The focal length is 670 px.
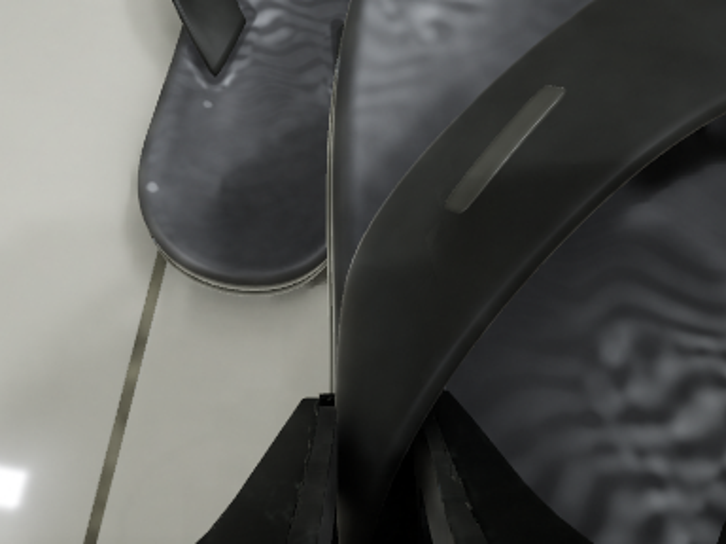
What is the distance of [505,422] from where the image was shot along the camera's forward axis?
0.112 m

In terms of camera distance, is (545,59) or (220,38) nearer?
(545,59)

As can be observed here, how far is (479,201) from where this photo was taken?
0.086 metres

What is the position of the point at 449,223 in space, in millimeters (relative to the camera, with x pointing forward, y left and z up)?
(87, -11, 6)

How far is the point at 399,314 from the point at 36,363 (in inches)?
7.30

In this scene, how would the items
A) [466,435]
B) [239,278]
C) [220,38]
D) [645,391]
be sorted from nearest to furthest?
[466,435] → [645,391] → [239,278] → [220,38]

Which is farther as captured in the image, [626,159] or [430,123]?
[430,123]

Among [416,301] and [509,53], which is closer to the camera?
[416,301]

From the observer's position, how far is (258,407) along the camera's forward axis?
23.5 centimetres

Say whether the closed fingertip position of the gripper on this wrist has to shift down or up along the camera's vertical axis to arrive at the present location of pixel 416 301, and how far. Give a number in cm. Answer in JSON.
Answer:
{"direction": "up", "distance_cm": 1.9}

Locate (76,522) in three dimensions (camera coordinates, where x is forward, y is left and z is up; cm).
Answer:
(21.8, 9.4, -8.2)

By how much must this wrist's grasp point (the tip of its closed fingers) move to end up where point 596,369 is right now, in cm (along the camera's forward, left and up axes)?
(1.8, -3.8, 0.6)

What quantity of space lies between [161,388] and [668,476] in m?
0.169

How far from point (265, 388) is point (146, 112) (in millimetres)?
113

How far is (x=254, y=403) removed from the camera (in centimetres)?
23.5

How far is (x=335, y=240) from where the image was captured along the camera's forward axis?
4.64 inches

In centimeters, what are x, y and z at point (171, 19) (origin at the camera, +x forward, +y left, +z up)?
(26.2, 7.5, 9.9)

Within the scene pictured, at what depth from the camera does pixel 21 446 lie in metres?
0.220

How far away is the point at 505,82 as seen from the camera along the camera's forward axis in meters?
0.099

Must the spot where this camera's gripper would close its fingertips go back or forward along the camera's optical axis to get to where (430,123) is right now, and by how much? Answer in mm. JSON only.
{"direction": "forward", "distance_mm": 27}

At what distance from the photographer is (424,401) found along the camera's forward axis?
0.078 metres

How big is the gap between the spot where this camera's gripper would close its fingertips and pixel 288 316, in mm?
148

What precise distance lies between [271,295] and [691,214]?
0.151 meters

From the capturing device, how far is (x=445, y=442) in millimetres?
78

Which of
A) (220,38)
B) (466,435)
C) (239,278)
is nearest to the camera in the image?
(466,435)

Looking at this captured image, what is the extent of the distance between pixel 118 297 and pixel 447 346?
0.185m

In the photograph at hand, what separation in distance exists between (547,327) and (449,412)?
38mm
